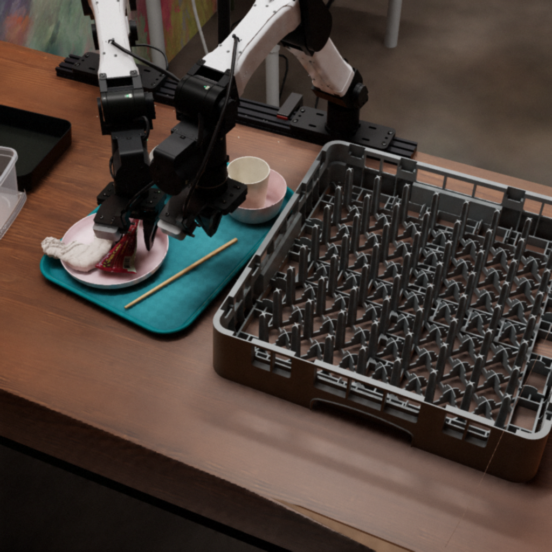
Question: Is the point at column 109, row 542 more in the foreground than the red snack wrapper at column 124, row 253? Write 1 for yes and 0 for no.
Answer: 0

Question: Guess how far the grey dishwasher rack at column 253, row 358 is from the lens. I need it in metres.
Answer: 1.29 metres

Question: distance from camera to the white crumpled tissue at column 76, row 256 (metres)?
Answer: 1.48 metres

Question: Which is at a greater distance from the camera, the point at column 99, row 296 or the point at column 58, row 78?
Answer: The point at column 58, row 78

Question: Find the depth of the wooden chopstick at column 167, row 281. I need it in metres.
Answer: 1.47 metres

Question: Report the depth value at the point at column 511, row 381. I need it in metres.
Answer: 1.26 metres

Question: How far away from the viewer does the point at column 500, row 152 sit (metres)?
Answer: 2.93 metres

